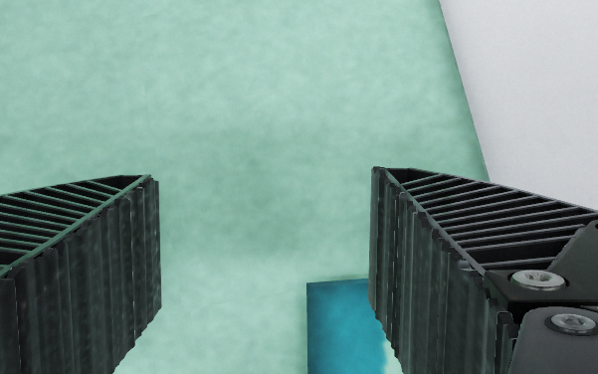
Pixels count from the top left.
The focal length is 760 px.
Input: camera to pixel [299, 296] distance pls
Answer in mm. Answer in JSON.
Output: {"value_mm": 169}
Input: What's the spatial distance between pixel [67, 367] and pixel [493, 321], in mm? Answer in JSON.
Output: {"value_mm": 55}
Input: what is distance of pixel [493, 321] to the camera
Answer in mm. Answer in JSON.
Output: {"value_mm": 71}
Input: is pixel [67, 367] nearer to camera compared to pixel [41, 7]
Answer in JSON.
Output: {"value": true}
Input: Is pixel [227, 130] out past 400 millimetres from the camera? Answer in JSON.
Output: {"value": false}
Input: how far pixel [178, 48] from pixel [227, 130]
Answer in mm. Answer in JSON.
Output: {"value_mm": 24}
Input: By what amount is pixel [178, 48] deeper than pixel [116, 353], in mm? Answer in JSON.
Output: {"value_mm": 64}
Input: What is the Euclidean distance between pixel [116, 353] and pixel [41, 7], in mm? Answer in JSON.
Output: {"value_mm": 101}
